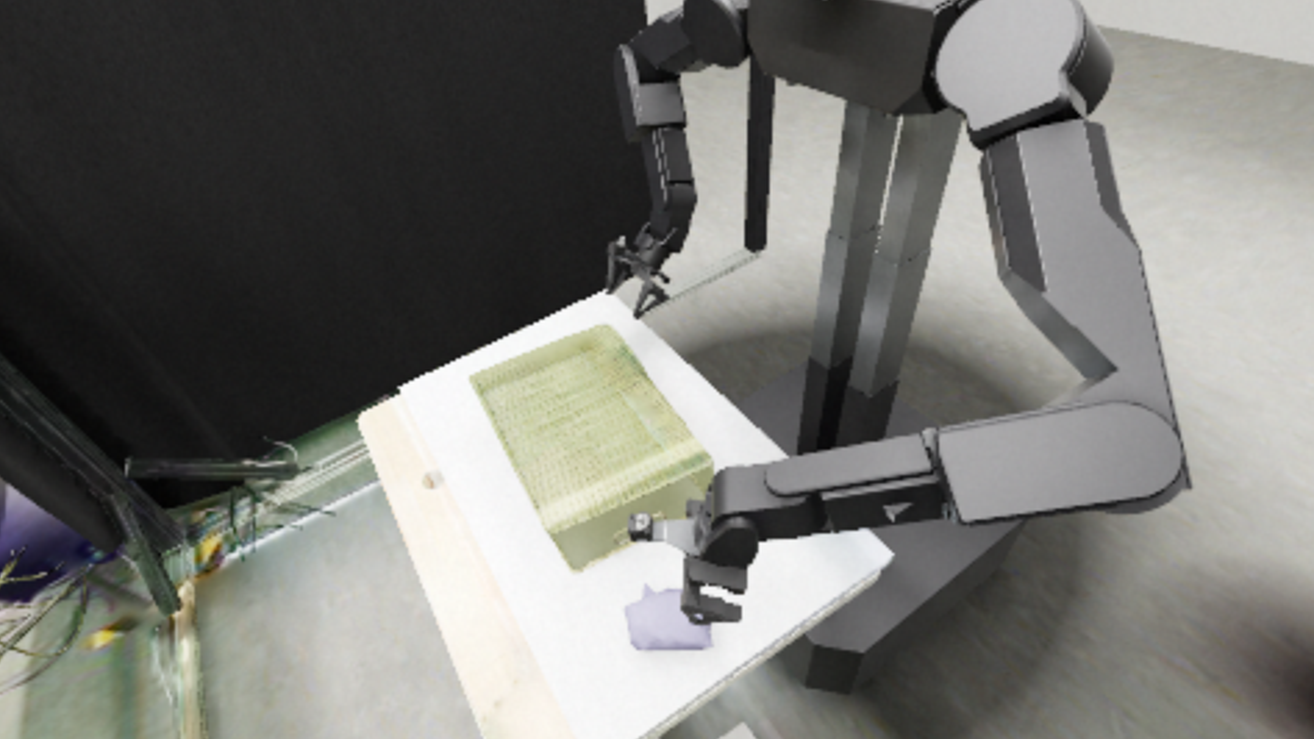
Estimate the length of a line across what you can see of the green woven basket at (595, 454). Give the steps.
Real size ~ 26.7 cm
Edge pixels: (518, 477), (667, 400)
Size in the image = sqrt((667 - 518)**2 + (477 - 400)**2) = 168 px
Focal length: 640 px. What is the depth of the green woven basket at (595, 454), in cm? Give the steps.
Distance from the camera = focal length * real size / size in the image = 640 * 26.7 / 168 = 101.7 cm
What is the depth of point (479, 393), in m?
1.095
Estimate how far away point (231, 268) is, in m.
1.686
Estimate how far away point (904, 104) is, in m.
0.689
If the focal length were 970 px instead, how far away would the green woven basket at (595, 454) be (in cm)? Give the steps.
Distance from the camera = focal length * real size / size in the image = 970 * 26.7 / 168 = 154.2 cm
